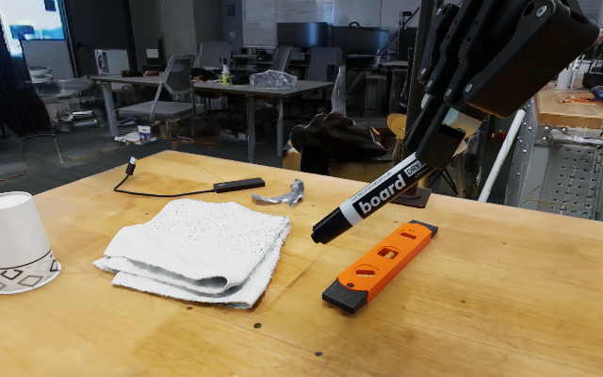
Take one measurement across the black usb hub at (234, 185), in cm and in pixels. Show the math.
Actual size ≈ 9.3 cm
Opposite edges: (214, 188), (264, 181)
Size in the image = √((264 - 214)² + (188 - 181)²) = 50 px
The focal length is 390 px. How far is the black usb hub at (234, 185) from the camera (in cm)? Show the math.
Depth = focal length × actual size / size in the image = 390 × 9.3 / 50 = 72.5 cm
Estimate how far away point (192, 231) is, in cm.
54.7
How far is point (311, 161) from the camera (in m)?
1.109
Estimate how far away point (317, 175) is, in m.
0.809
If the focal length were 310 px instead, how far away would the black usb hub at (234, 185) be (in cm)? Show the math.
Depth = focal length × actual size / size in the image = 310 × 9.3 / 50 = 57.7 cm
